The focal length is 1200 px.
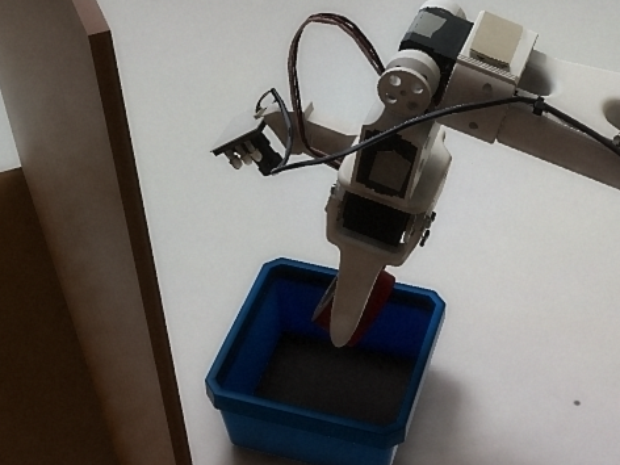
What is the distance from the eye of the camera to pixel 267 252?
0.806 meters

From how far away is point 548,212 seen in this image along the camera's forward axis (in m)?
0.832

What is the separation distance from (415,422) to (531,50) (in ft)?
0.847

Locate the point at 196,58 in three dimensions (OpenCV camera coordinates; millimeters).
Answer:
(-93, -142, 978)

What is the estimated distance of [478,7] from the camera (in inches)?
40.58

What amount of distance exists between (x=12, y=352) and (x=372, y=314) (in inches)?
9.71

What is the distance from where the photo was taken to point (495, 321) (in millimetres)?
756

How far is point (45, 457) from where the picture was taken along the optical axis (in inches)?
26.67

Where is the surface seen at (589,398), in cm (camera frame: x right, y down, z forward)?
(16.6, 9.9, 70.8)

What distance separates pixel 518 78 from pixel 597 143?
0.044 meters

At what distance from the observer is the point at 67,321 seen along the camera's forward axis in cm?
75.6

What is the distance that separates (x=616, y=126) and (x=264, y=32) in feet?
1.680

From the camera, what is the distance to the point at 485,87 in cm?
51.4

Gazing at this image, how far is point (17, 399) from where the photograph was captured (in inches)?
27.92

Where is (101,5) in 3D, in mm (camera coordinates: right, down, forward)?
(-180, -196, 1039)

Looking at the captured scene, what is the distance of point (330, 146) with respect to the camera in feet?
1.988
